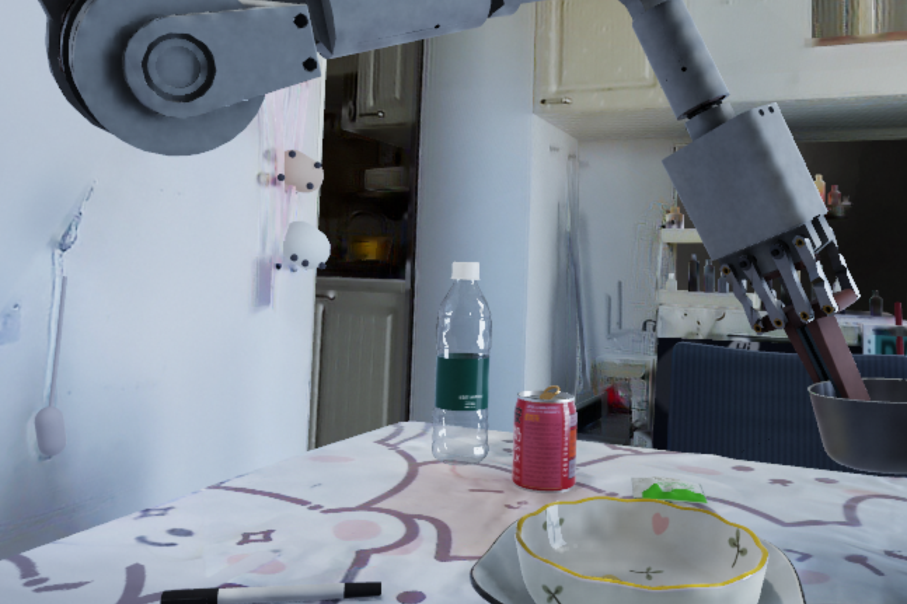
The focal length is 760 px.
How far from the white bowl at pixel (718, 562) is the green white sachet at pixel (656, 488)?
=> Approx. 252 millimeters
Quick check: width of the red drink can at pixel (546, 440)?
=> Approx. 63 millimeters
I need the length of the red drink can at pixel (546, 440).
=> Approx. 102 millimeters
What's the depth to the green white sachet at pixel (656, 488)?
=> Approx. 735 millimeters
